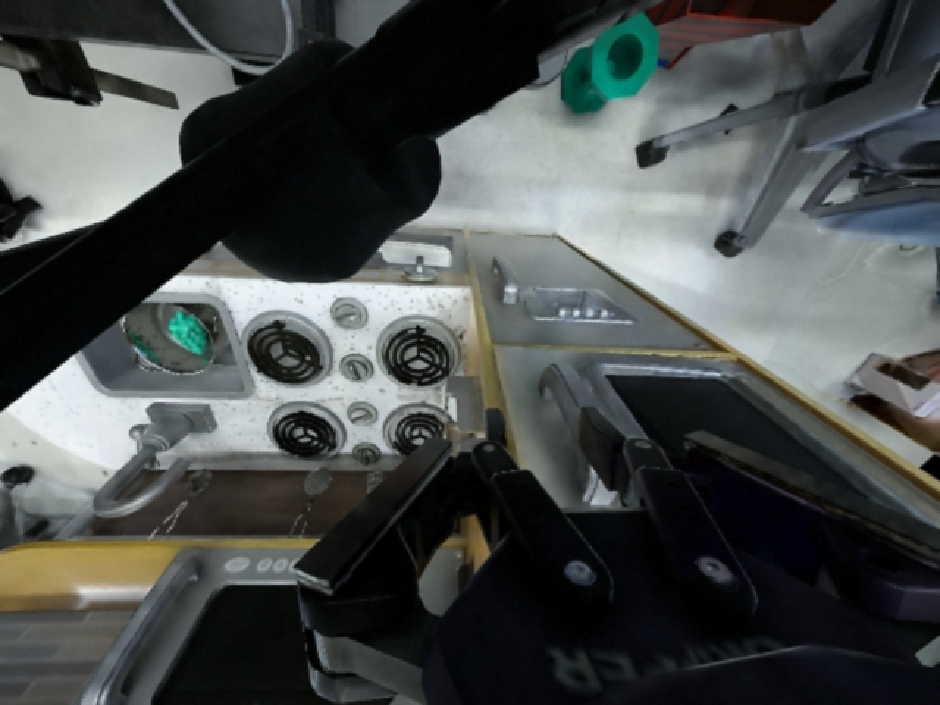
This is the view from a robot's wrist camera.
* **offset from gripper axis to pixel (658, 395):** 12.0 cm right / 2.6 cm down
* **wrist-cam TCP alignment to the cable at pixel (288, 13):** 14.6 cm left / 22.8 cm up
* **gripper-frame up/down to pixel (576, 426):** 1.3 cm down
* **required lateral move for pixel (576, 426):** right
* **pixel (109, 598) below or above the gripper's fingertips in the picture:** below
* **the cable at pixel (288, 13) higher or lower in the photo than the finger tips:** higher
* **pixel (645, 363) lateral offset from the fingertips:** 12.2 cm right
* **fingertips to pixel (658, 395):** 16.1 cm
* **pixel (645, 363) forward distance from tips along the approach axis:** 13.4 cm
